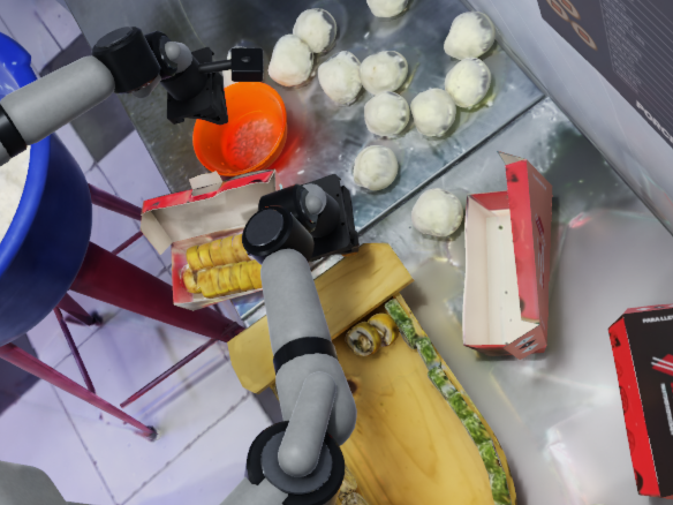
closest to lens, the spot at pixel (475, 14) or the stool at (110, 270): the spot at pixel (475, 14)
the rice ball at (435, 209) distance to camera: 4.2 feet
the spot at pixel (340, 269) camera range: 4.2 feet
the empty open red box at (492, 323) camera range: 4.1 feet
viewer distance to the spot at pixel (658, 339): 3.6 feet
